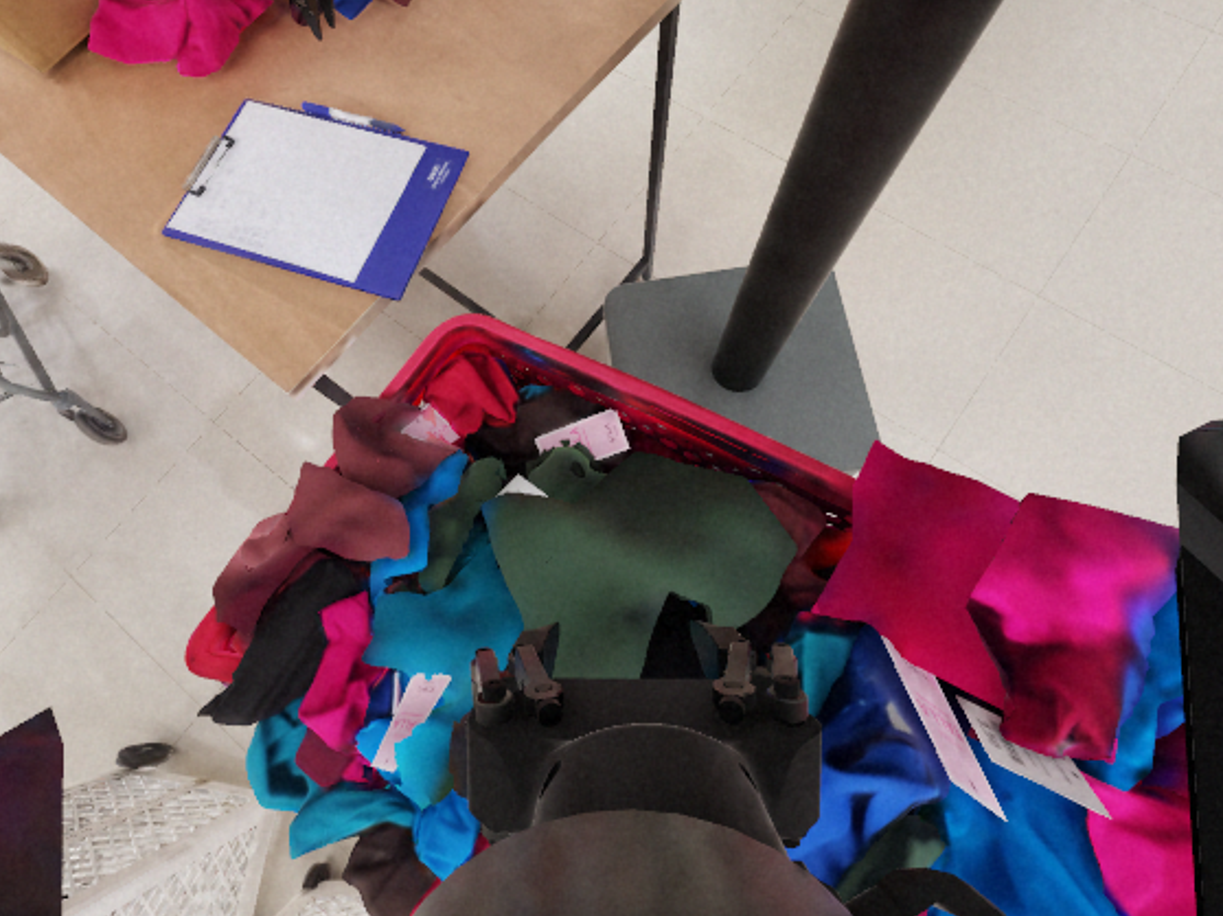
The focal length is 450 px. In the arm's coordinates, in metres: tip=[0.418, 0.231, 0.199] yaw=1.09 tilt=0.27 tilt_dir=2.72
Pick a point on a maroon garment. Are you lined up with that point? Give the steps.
Maroon garment: pixel (332, 518)
Spot straight below the gripper: (622, 620)
Gap right in the picture ≈ -0.257 m
Gap up in the picture ≈ 0.092 m
Picture right, in the arm's axes = (cos(yaw), sin(yaw)) = (cos(1.09), sin(1.09)) = (0.462, 0.887)
Picture up, in the arm's axes = (-sin(yaw), cos(yaw)) = (-0.887, 0.462)
Move = gap right × picture right + gap up × picture up = -0.257 × (0.462, 0.887) + 0.092 × (-0.887, 0.462) = (-0.200, -0.185) m
Target = tip + move = (0.418, 0.231) + (-0.200, -0.185) = (0.218, 0.046) m
Length of the move = √((-0.200)² + (-0.185)²) = 0.272 m
Lined up (within 0.02 m)? 0.272 ≥ 0.02, so no
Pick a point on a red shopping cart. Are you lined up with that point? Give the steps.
Red shopping cart: pixel (796, 470)
Spot straight below the gripper: (622, 620)
Gap right in the picture ≈ 0.154 m
Gap up in the picture ≈ 0.123 m
Picture right, in the arm's axes = (cos(yaw), sin(yaw)) = (cos(1.09), sin(1.09)) = (0.462, 0.887)
Picture up, in the arm's axes = (-sin(yaw), cos(yaw)) = (-0.887, 0.462)
Move = gap right × picture right + gap up × picture up = 0.154 × (0.462, 0.887) + 0.123 × (-0.887, 0.462) = (-0.038, 0.193) m
Target = tip + move = (0.418, 0.231) + (-0.038, 0.193) = (0.380, 0.424) m
Length of the move = √((-0.038)² + 0.193²) = 0.197 m
Lined up (within 0.02 m)? 0.197 ≥ 0.02, so no
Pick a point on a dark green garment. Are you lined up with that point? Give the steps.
Dark green garment: pixel (647, 509)
Spot straight below the gripper: (622, 620)
Gap right in the picture ≈ 0.021 m
Gap up in the picture ≈ 0.082 m
Picture right, in the arm's axes = (cos(yaw), sin(yaw)) = (cos(1.09), sin(1.09)) = (0.462, 0.887)
Picture up, in the arm's axes = (-sin(yaw), cos(yaw)) = (-0.887, 0.462)
Move = gap right × picture right + gap up × picture up = 0.021 × (0.462, 0.887) + 0.082 × (-0.887, 0.462) = (-0.063, 0.057) m
Target = tip + move = (0.418, 0.231) + (-0.063, 0.057) = (0.355, 0.288) m
Length of the move = √((-0.063)² + 0.057²) = 0.085 m
Lined up (within 0.02 m)? 0.085 ≥ 0.02, so no
